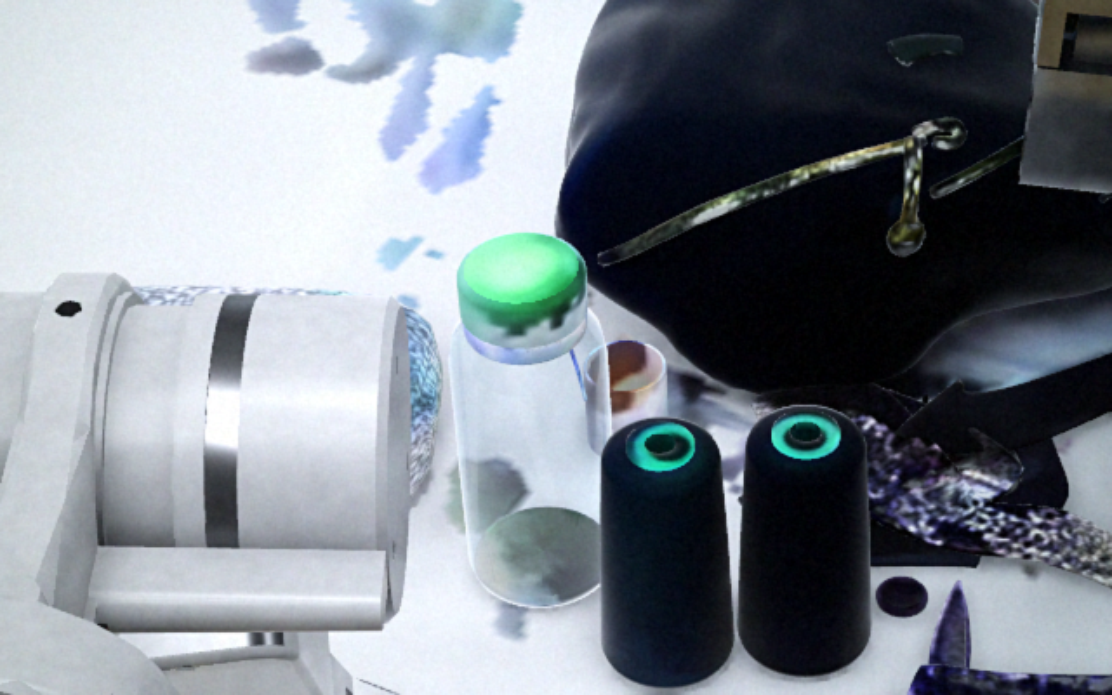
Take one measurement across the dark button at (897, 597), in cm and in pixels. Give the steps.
True span ~ 2.2 cm
Edges: (875, 597), (927, 597)
Span in the image = 927 - 875 = 52 px
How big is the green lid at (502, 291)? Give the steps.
True span ~ 5.2 cm
Edges: (457, 291), (586, 291)
Span in the image = 586 - 457 = 129 px
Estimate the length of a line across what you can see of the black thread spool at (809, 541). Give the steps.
True span ~ 5.3 cm
Edges: (740, 541), (870, 541)
Span in the image = 870 - 740 = 130 px
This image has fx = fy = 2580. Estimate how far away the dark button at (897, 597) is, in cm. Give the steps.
Distance from the camera = focal length * true span / span in the image = 2580 * 2.2 / 52 = 109.2 cm
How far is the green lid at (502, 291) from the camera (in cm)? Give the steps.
Distance from the camera = focal length * true span / span in the image = 2580 * 5.2 / 129 = 104.0 cm
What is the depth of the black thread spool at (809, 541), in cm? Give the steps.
Distance from the camera = focal length * true span / span in the image = 2580 * 5.3 / 130 = 105.2 cm
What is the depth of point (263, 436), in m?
0.486
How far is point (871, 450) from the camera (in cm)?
116.9
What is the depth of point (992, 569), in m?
1.123
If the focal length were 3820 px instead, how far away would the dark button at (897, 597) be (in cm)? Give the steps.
Distance from the camera = focal length * true span / span in the image = 3820 * 2.2 / 52 = 161.6 cm
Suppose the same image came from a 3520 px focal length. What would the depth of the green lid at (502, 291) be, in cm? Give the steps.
Distance from the camera = focal length * true span / span in the image = 3520 * 5.2 / 129 = 141.9 cm
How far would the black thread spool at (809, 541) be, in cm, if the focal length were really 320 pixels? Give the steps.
Distance from the camera = focal length * true span / span in the image = 320 * 5.3 / 130 = 13.0 cm
